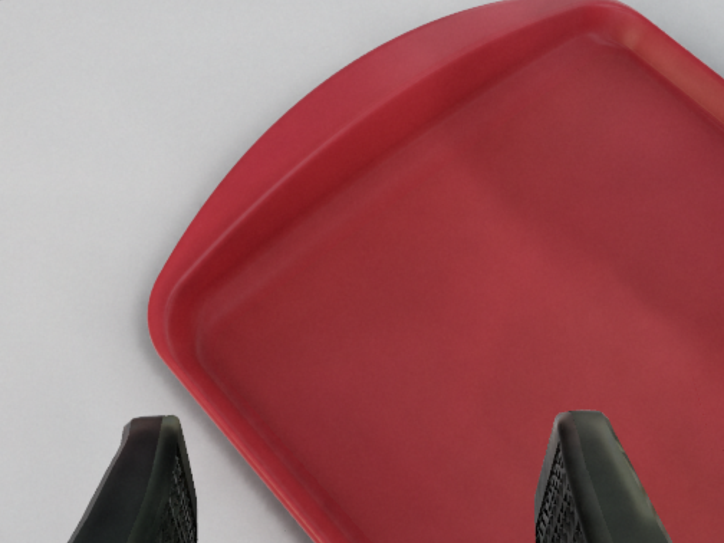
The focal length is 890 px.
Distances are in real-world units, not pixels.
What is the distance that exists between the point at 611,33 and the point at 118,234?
235 mm

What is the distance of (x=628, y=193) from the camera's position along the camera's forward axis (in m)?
0.37

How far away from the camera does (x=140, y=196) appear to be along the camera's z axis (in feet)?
1.16

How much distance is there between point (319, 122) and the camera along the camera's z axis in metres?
0.34

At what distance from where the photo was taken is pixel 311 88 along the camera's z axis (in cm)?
38.5

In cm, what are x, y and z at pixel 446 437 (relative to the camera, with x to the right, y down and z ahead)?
(2.9, 5.8, 31.3)

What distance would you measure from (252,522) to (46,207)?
0.15 m

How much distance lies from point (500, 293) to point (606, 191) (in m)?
0.07

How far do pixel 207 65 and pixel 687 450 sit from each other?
248 mm

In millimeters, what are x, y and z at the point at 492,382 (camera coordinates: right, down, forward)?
(47, 40, 324)

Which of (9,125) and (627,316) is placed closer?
(627,316)

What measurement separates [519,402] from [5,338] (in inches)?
7.32

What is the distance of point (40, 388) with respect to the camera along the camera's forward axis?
313mm

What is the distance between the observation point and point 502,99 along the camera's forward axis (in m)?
0.38

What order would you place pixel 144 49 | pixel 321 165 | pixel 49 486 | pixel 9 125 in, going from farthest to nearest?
1. pixel 144 49
2. pixel 9 125
3. pixel 321 165
4. pixel 49 486

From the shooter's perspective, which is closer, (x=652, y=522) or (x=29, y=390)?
(x=652, y=522)

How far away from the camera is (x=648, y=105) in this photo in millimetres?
391

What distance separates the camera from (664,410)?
32.4 centimetres

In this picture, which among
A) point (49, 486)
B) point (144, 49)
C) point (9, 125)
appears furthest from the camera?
point (144, 49)

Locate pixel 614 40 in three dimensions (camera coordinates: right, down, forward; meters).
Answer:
(0.115, -0.105, 0.405)

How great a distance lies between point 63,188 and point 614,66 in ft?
0.80

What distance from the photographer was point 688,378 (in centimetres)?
33.1

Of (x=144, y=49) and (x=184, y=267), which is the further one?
(x=144, y=49)
